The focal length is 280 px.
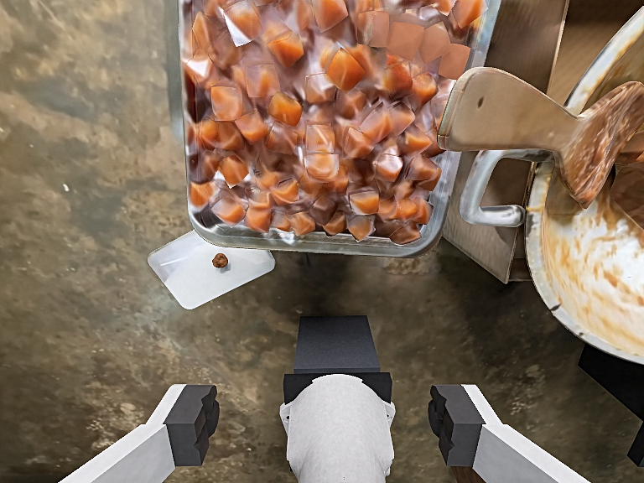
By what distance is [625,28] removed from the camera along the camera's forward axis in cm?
19.3

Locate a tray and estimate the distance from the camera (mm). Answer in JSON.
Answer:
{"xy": [342, 246], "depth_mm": 287}

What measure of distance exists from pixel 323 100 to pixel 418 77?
0.266ft

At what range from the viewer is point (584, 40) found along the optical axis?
303mm

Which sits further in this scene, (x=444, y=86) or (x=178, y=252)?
(x=178, y=252)

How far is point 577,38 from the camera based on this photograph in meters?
0.30

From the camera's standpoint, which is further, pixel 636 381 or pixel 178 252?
pixel 636 381

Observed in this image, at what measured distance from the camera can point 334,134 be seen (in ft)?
0.77

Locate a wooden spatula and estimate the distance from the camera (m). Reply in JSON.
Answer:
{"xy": [502, 114], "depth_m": 0.149}

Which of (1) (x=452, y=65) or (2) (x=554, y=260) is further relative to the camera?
(2) (x=554, y=260)

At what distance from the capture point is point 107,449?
7.5cm

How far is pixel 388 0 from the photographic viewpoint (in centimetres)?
20.1

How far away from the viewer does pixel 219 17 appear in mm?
226

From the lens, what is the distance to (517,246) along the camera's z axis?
380mm

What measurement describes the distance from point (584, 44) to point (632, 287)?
0.921 ft

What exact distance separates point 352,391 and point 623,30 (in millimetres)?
462

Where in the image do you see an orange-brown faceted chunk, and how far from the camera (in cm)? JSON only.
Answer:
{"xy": [365, 226], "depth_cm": 27.6}

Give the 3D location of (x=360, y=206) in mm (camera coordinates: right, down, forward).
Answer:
(36, -32, 260)

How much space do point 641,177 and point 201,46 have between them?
44.7 cm

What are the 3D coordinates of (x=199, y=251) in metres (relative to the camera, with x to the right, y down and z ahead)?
(-0.209, 0.016, 0.476)
